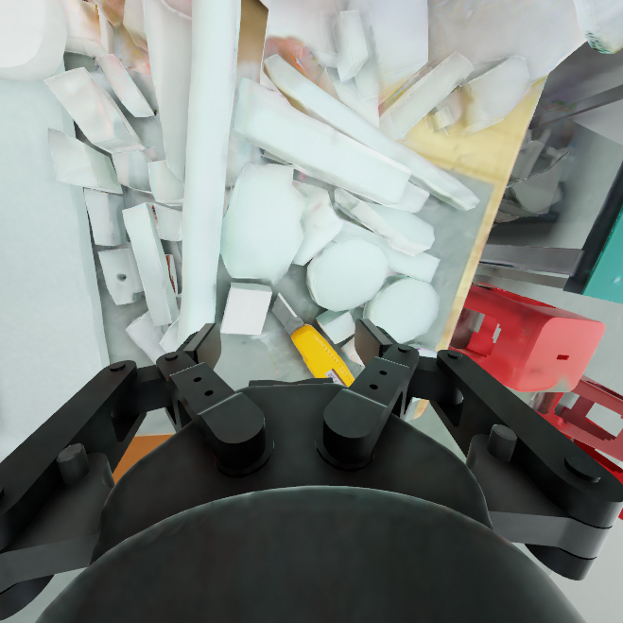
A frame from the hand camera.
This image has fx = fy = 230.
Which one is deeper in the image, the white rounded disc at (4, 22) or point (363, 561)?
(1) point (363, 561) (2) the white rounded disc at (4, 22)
(2)
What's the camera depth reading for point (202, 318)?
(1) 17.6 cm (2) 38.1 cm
(1)
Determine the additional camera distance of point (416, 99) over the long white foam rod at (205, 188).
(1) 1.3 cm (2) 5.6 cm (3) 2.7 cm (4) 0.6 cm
(2)
